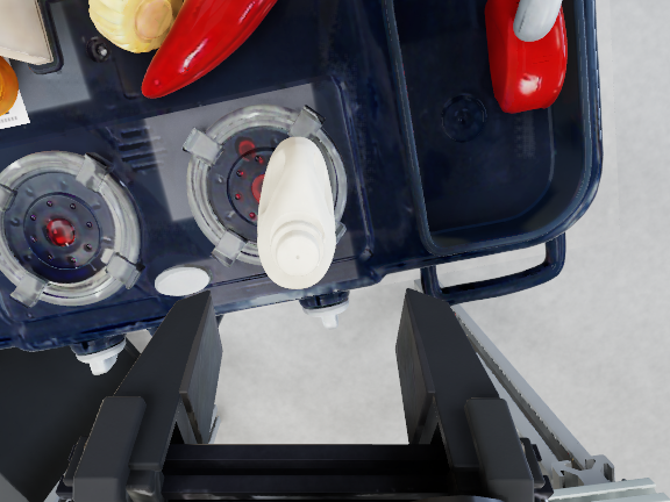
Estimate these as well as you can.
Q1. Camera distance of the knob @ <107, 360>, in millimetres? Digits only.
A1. 268

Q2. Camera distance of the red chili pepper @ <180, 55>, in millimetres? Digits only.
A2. 201

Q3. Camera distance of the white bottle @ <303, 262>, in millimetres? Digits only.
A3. 140

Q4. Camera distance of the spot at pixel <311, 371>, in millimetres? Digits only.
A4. 850

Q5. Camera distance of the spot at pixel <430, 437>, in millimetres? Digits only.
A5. 104

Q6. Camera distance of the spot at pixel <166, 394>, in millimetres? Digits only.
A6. 97

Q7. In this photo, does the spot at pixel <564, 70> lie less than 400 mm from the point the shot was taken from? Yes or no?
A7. yes

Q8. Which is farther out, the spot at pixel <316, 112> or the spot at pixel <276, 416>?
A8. spot at pixel <276, 416>

